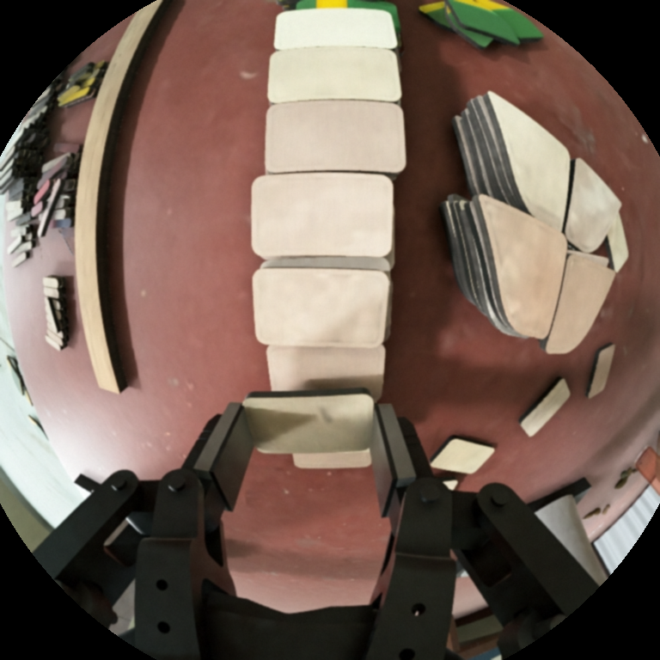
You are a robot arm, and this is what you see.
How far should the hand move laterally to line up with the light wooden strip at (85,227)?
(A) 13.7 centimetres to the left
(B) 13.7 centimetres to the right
(A) 13.7 centimetres to the left
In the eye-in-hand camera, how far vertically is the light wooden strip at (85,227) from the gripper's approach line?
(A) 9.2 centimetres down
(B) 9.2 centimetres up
(B) 9.2 centimetres up
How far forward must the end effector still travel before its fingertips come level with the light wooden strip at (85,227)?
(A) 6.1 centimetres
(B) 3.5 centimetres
(B) 3.5 centimetres
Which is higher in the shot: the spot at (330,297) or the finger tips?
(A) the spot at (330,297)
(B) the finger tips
(A) the spot at (330,297)
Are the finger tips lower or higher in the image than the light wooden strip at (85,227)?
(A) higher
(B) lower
(B) lower
